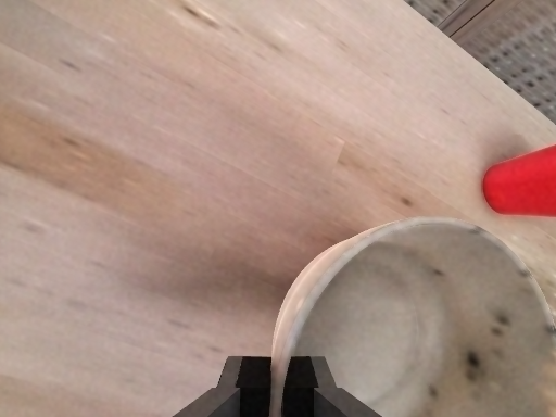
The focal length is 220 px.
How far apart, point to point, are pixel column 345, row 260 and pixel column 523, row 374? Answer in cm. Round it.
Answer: 10 centimeters
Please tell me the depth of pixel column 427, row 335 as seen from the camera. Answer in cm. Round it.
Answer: 12 centimeters
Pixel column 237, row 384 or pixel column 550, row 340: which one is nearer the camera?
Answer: pixel column 237, row 384
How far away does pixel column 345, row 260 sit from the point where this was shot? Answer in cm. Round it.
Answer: 7 centimeters
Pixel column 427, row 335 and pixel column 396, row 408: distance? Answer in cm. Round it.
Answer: 4 centimeters
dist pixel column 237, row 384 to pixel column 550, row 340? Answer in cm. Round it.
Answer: 12 centimeters
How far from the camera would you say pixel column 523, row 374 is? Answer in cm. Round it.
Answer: 9 centimeters
